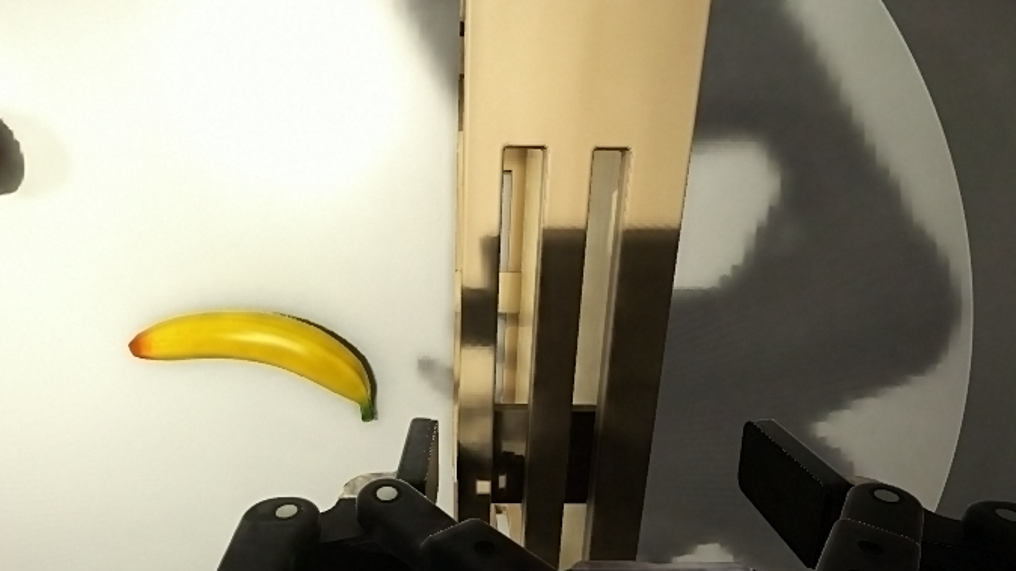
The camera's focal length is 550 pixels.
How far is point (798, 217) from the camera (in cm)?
40.9
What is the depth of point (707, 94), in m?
0.38
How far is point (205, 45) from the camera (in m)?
0.37
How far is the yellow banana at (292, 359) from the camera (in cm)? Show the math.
Physical size: about 15.4 cm
Opposite edges: (160, 322), (369, 381)
Size in pixels = sqrt((369 - 160)^2 + (381 - 322)^2) = 217 px
Depth = focal length * physical size / size in pixels = 550 * 15.4 / 217 = 39.0 cm
